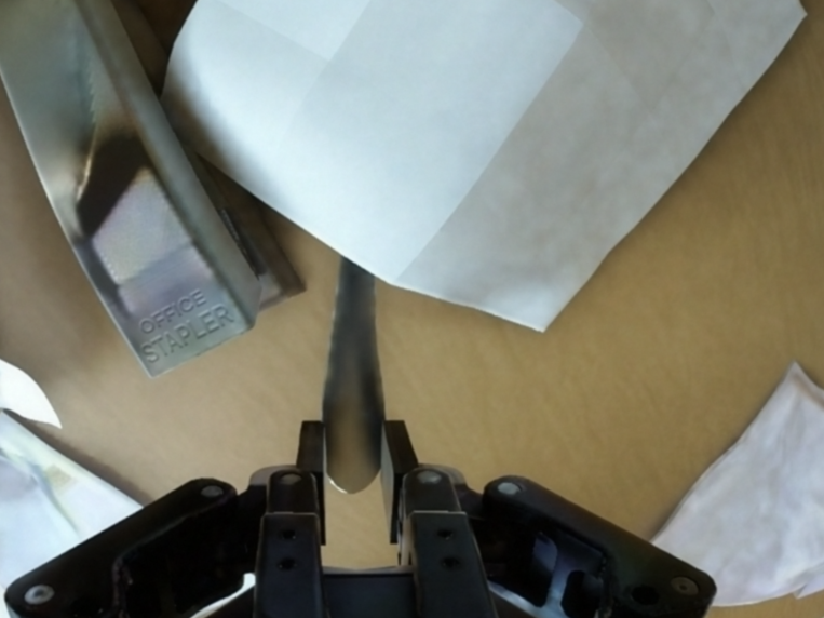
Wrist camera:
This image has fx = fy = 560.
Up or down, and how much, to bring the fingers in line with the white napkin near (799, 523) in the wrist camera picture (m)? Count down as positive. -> 0.087
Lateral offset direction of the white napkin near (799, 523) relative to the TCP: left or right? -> right
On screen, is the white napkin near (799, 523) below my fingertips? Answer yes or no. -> Yes.
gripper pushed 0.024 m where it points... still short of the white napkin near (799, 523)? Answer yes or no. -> Yes.
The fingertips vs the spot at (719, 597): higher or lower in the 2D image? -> Higher.
